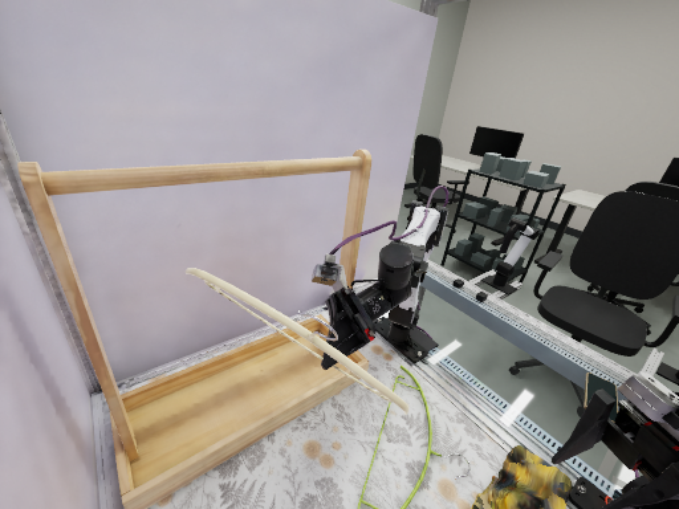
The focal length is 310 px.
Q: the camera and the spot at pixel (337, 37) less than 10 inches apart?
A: No
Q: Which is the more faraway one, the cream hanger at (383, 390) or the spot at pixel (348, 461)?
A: The spot at pixel (348, 461)
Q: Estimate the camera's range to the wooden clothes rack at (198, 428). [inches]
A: 27.0 inches
